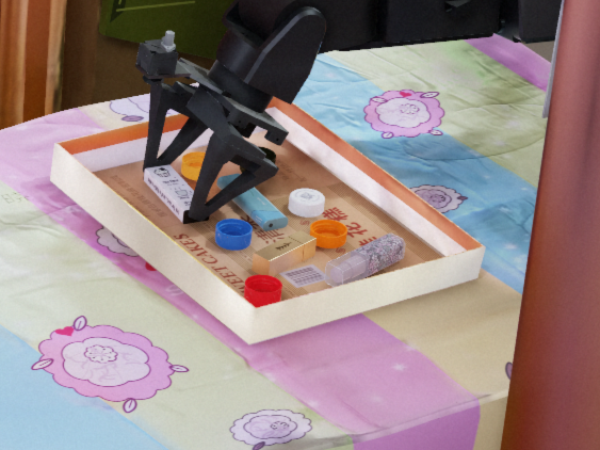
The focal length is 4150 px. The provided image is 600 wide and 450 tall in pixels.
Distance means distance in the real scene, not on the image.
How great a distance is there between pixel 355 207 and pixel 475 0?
202mm

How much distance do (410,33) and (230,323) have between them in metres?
0.327

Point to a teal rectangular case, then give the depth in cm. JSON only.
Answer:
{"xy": [260, 213], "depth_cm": 345.4}

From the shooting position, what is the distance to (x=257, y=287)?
132.26 inches

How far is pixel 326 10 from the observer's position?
343.2cm

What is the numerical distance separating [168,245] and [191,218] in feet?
0.297

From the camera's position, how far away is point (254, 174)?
3.439 metres

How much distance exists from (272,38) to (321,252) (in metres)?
0.181

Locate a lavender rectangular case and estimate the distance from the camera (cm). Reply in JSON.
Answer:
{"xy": [165, 176], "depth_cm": 349.2}

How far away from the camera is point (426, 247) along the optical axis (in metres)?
3.450

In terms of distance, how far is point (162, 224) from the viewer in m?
3.445

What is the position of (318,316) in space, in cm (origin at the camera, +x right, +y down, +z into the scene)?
(1.5, 7.3, 332.2)

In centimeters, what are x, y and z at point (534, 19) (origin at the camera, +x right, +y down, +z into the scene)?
(19.5, -17.1, 345.8)

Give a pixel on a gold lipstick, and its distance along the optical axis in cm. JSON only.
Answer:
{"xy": [282, 257], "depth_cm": 338.6}

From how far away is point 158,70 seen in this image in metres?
3.395

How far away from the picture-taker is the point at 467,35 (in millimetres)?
3501

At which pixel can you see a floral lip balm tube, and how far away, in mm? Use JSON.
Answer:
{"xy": [379, 259], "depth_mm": 3398}

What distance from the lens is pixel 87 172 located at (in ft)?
11.309
